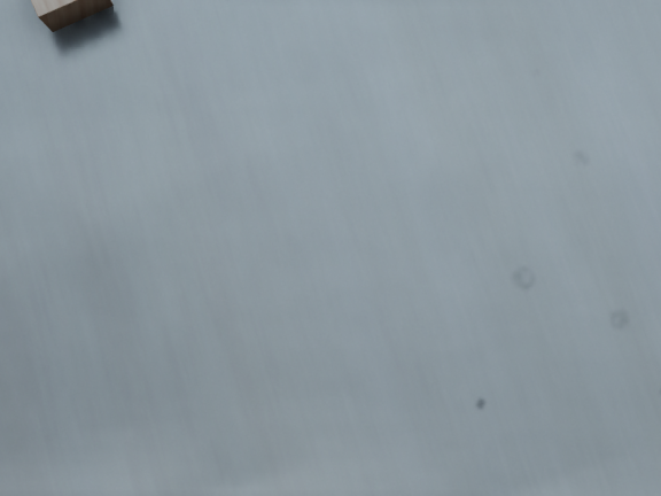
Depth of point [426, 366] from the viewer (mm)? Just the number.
121
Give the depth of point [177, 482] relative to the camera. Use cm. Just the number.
11.4
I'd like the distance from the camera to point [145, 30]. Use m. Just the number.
0.124
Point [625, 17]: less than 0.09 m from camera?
No
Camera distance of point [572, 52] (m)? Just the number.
0.130
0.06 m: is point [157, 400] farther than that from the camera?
Yes
